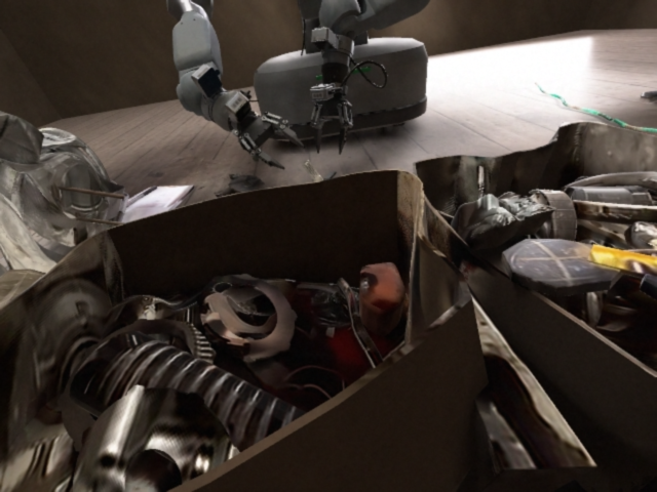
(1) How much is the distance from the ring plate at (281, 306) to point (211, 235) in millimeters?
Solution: 117 millimetres
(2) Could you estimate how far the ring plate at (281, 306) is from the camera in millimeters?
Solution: 327 millimetres
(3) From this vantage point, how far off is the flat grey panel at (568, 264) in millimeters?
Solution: 204 millimetres
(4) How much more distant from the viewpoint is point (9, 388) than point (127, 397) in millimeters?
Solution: 30 millimetres
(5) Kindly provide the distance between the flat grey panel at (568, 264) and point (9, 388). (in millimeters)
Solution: 430 millimetres
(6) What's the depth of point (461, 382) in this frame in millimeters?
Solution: 144 millimetres
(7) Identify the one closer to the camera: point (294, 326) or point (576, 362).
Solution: Point (576, 362)
